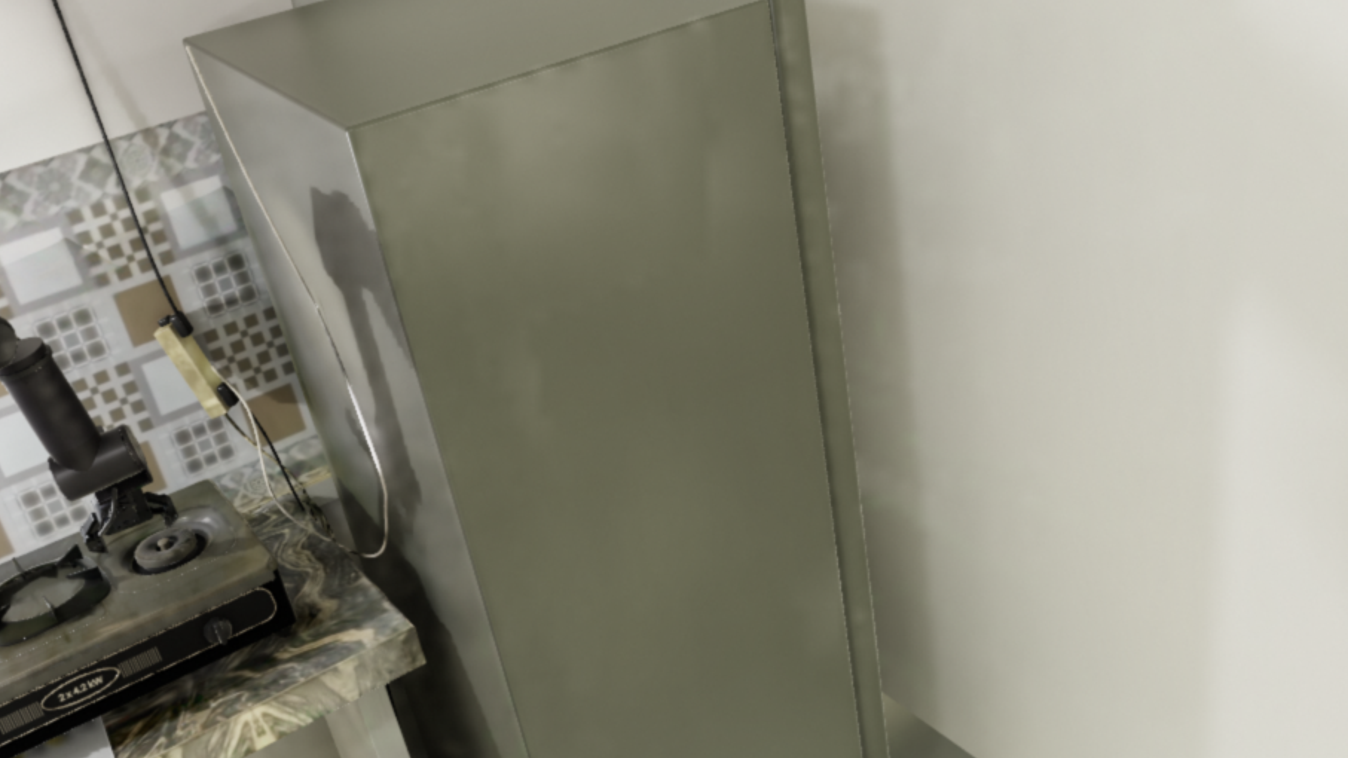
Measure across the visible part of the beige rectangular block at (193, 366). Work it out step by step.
Physical size: about 19.8 cm
Endpoints: (166, 325), (224, 413)
Size in pixels = sqrt((224 - 166)^2 + (413 - 325)^2) = 105 px
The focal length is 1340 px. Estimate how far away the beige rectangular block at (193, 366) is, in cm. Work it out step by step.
Distance from the camera = focal length * physical size / size in pixels = 1340 * 19.8 / 105 = 252.7 cm
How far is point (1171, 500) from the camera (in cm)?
219.0
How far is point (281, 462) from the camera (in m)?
2.809
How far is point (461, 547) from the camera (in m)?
2.021
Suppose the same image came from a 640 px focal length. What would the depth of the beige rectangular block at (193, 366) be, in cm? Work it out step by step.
Distance from the camera = focal length * physical size / size in pixels = 640 * 19.8 / 105 = 120.7 cm
